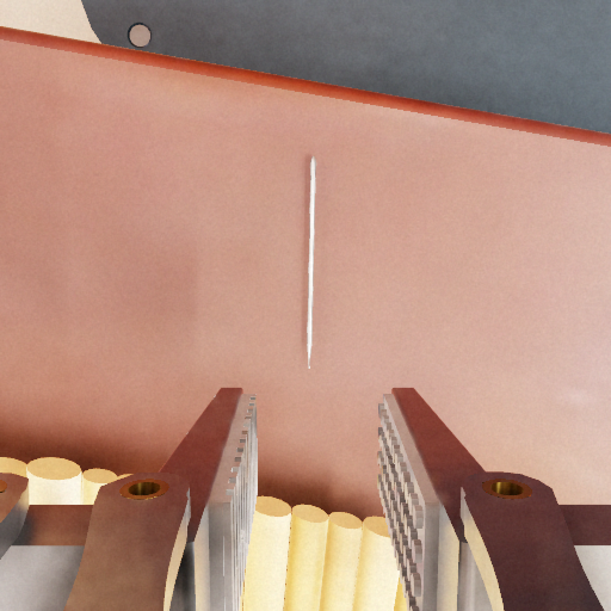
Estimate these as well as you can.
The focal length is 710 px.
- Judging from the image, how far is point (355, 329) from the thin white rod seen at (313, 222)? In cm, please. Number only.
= 3.3
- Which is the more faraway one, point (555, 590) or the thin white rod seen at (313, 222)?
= thin white rod seen at (313, 222)
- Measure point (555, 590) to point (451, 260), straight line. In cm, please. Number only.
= 14.0
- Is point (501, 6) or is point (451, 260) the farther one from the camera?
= point (501, 6)
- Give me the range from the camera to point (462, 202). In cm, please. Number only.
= 19.7
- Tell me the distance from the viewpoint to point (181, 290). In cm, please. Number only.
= 20.1
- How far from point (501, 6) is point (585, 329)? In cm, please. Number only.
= 23.3
